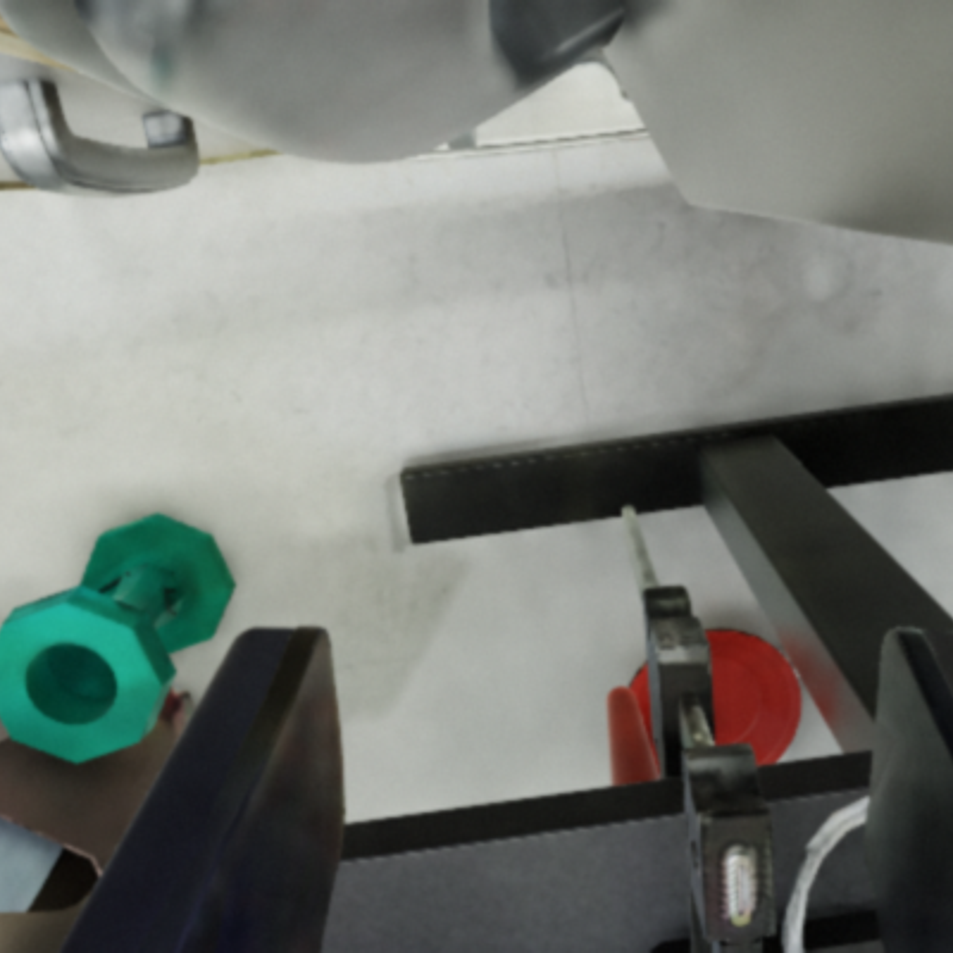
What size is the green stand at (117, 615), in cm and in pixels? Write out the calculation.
Real size ≈ 23.7 cm
Edge pixels: (31, 745), (180, 521)
Size in pixels = √((180 − 31)² + (745 − 521)²) = 269 px
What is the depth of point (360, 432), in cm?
98.4
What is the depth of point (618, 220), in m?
0.945
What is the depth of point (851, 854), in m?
0.304
